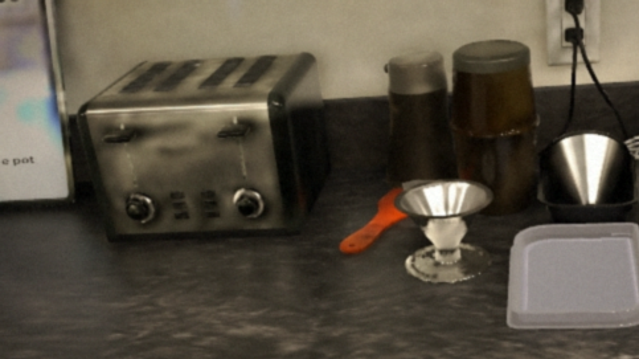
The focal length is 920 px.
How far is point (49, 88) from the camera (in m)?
1.327
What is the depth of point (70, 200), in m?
1.349
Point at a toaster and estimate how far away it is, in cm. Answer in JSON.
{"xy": [177, 139], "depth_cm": 114.3}
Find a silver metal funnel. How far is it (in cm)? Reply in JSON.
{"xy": [589, 178], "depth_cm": 115.3}
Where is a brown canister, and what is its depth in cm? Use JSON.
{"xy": [499, 100], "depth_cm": 112.3}
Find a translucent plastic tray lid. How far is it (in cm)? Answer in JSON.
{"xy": [549, 288], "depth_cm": 101.3}
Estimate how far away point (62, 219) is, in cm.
131.2
